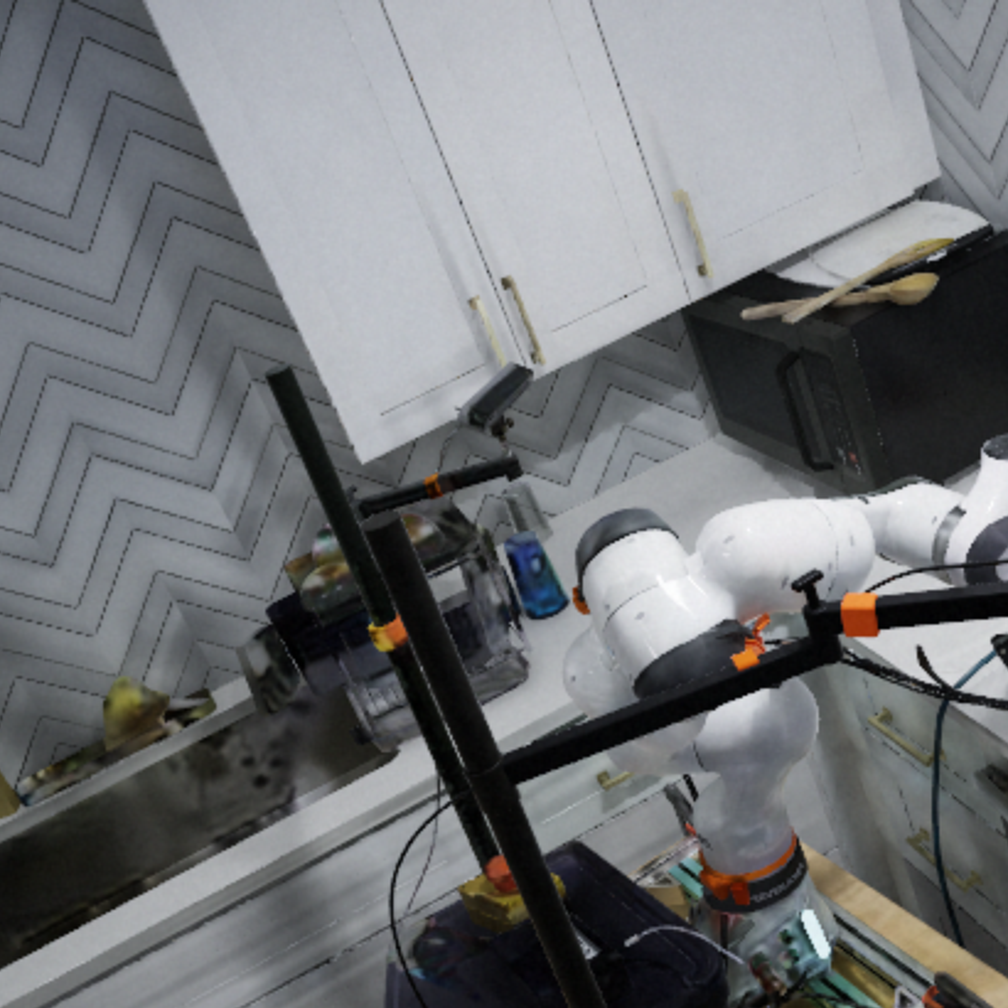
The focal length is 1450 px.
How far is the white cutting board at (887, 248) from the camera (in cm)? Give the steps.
Physical size ≈ 25.5 cm
Edges: (829, 275), (971, 211)
Apparent size = sqrt((971 - 829)^2 + (275 - 211)^2) = 156 px
Distance = focal length * physical size / apparent size = 1450 * 25.5 / 156 = 237.0 cm
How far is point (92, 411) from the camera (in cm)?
242.7
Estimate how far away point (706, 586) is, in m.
1.340
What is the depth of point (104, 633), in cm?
255.7
